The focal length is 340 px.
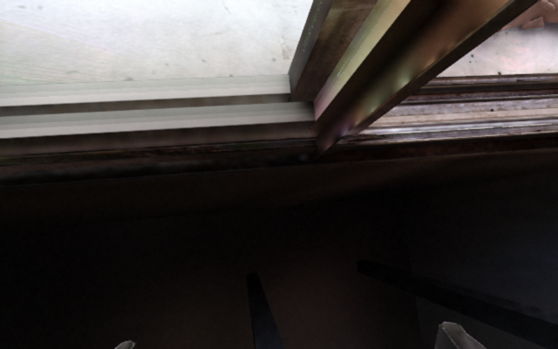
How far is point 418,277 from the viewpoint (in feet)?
3.186

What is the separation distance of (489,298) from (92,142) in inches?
30.11

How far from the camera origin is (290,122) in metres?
0.284

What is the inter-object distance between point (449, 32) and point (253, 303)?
82.5 centimetres

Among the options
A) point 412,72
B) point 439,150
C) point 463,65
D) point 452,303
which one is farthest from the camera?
point 452,303

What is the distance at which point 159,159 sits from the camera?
0.326 metres

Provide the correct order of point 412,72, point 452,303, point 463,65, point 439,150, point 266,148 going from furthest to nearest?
point 452,303 > point 463,65 > point 439,150 > point 266,148 > point 412,72

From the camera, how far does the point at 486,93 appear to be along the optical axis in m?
0.397

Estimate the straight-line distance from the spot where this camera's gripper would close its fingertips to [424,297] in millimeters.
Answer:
935

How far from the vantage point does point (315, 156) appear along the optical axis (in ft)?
1.150

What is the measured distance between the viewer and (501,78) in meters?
0.383

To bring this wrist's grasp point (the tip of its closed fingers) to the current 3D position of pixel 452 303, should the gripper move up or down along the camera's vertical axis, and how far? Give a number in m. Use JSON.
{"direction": "down", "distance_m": 0.247}

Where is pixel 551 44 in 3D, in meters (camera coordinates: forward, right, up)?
(0.454, 0.364, 0.173)

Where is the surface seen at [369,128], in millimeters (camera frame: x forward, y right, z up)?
(359, 95, 48)

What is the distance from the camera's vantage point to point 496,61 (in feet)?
1.438

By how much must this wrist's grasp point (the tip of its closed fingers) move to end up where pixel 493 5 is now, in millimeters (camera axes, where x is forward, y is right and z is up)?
(13, 66, 103)

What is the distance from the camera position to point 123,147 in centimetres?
31.2

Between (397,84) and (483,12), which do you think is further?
(397,84)

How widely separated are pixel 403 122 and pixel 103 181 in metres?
0.320

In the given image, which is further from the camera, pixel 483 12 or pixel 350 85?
pixel 350 85

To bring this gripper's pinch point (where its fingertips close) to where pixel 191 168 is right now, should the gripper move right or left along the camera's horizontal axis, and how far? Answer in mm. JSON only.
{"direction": "left", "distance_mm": 92}

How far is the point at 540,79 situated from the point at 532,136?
66mm

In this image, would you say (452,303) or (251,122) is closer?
(251,122)

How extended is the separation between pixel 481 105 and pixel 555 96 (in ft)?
0.303

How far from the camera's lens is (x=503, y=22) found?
15.4 cm

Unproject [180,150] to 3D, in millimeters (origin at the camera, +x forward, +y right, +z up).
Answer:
(325, -94, 23)

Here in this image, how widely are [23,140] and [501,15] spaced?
0.320 meters
